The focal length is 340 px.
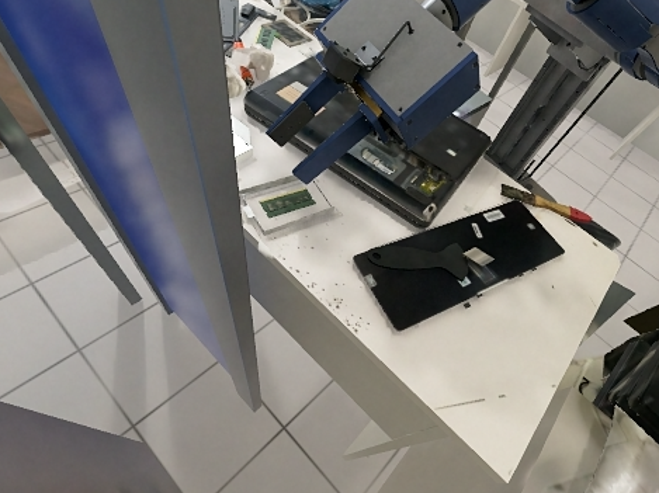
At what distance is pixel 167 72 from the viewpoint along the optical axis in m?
0.187

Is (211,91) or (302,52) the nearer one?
(211,91)

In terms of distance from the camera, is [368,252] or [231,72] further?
[231,72]

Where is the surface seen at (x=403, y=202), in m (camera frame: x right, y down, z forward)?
(0.097, -0.054, 0.437)

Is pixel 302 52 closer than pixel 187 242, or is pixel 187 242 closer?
pixel 187 242

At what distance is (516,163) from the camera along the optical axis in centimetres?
117.9

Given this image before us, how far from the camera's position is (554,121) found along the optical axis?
1.000 meters

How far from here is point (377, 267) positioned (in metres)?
0.395

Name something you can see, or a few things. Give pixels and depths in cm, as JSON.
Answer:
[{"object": "black plastic scraper", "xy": [415, 261], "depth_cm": 40.3}, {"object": "blue grey door", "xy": [117, 58], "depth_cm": 22.5}]

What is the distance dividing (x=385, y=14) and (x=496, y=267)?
0.304 m

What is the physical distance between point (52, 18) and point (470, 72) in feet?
1.154

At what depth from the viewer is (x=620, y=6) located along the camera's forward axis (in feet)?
1.173

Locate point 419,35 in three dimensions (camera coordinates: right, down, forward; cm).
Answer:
(8.0, -18.2, 31.1)

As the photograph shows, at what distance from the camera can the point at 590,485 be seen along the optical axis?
1.238 feet

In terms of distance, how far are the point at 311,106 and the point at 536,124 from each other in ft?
3.309

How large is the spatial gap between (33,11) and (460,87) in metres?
0.391

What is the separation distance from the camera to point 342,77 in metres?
0.317

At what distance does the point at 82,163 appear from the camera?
0.633 m
